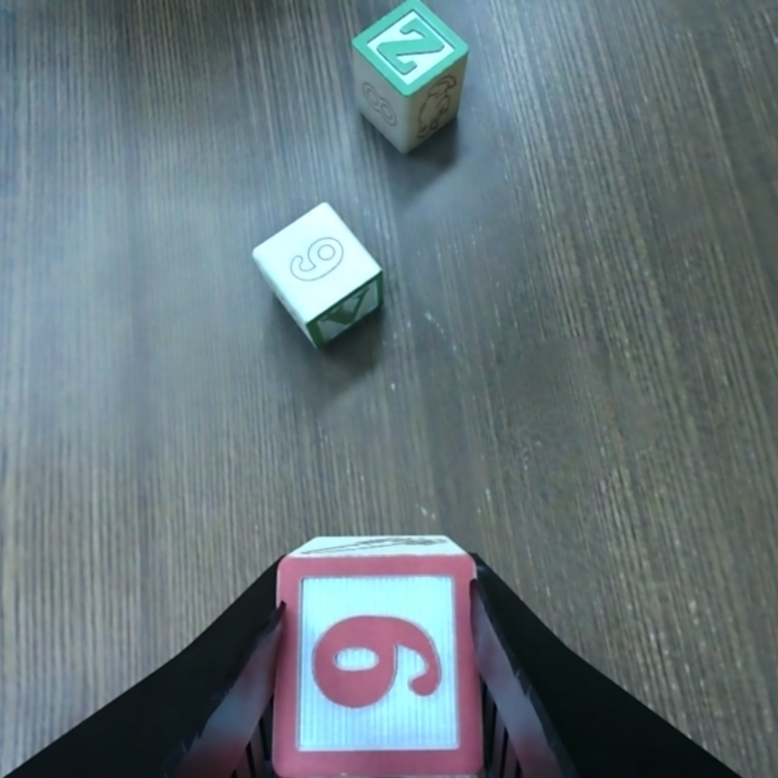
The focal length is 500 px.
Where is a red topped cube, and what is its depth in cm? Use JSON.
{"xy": [384, 680], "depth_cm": 7.2}
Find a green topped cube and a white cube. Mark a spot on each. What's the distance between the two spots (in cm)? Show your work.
Green topped cube: pixel (404, 101), depth: about 17.2 cm
White cube: pixel (315, 264), depth: about 15.7 cm
Difference in the image plane: about 6.6 cm
Depth difference = 17.2 - 15.7 = 1.5 cm
Total distance = sqrt(difference in the image plane^2 + depth difference^2) = sqrt(6.6^2 + 1.5^2) = 6.8 cm
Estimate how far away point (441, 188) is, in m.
0.196
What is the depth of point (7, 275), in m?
0.189
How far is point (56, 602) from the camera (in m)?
0.166
